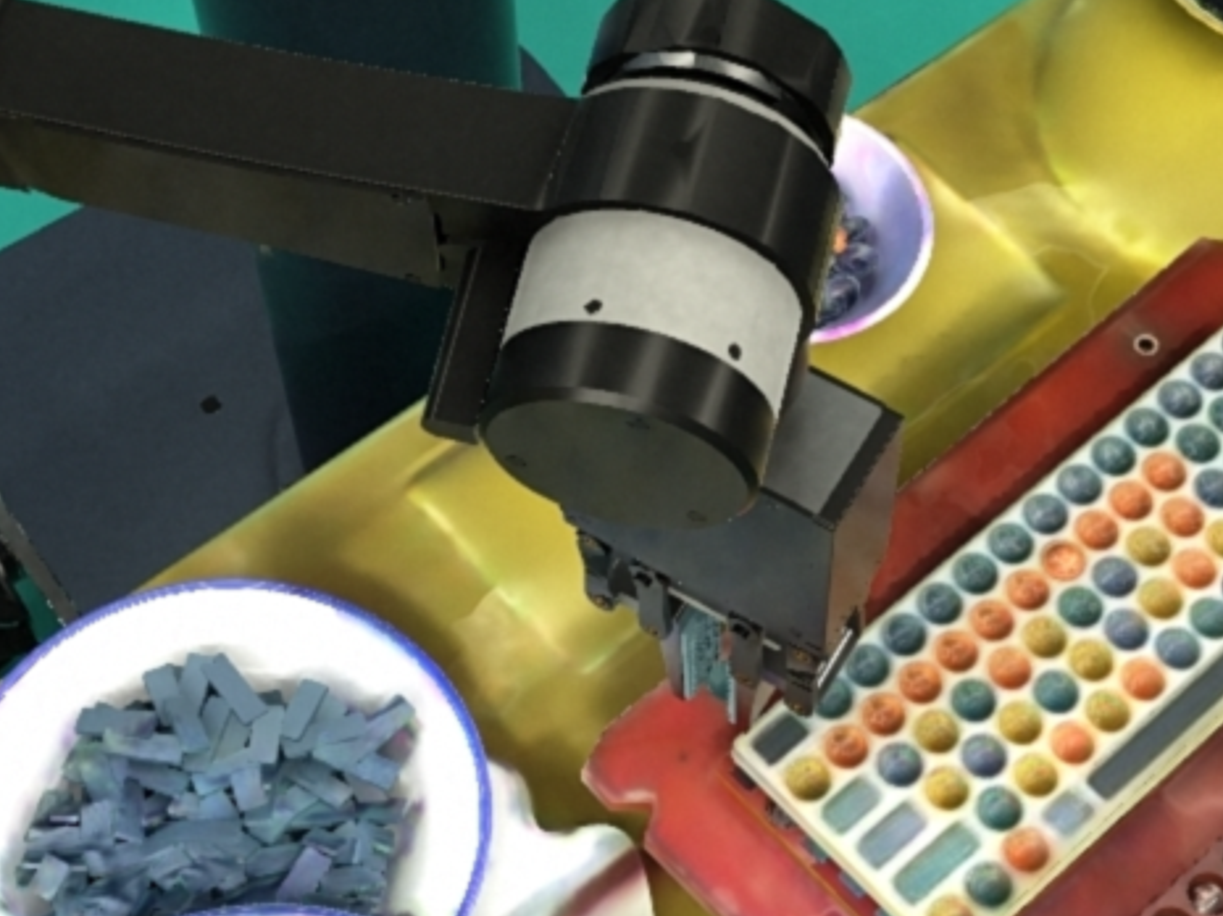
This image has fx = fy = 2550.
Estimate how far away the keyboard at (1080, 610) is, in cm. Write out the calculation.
True span ≈ 11.6 cm
Opposite edges: (996, 518), (1201, 741)
Apparent span = √((1201 − 996)² + (741 − 518)²) = 303 px
Depth = focal length × true span / apparent span = 2550 × 11.6 / 303 = 97.6 cm
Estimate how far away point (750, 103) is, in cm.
52.6
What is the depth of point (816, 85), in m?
0.540
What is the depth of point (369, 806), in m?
1.010
